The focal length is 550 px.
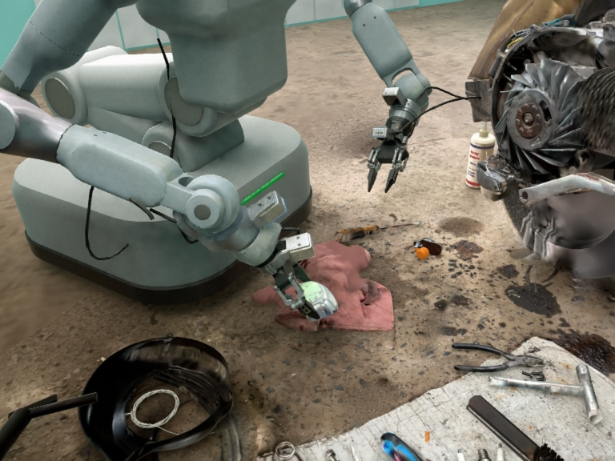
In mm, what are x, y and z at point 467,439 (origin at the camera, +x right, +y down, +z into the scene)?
(258, 339, 894)

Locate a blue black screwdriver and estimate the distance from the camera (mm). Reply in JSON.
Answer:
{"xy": [388, 446], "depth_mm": 864}

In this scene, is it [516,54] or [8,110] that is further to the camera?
[516,54]

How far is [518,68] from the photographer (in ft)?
3.581

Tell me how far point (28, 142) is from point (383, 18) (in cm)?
91.3

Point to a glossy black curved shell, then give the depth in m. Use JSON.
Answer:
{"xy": [190, 358], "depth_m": 1.062}

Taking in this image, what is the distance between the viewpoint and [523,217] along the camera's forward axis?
1335 millimetres

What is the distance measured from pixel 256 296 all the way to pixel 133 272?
26.4cm

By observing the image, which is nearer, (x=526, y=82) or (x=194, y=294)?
(x=526, y=82)

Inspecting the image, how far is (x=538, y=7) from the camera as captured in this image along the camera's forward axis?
44.80 inches

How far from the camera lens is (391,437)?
2.862 ft

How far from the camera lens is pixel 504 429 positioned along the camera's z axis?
2.937ft

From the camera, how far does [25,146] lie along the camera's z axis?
0.851m

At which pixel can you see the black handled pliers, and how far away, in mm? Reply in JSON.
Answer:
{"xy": [516, 361], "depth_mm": 1018}

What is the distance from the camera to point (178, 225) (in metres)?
0.891

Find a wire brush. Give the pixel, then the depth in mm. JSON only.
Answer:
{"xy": [541, 451], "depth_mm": 835}

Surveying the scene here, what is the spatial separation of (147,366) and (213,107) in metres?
0.509

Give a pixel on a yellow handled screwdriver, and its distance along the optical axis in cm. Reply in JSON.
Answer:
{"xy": [367, 230], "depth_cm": 140.3}

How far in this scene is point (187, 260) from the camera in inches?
43.35

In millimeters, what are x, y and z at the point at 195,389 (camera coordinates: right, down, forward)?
(-202, 288, 1001)

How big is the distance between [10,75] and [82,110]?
0.419 meters

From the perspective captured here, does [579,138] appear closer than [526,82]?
Yes
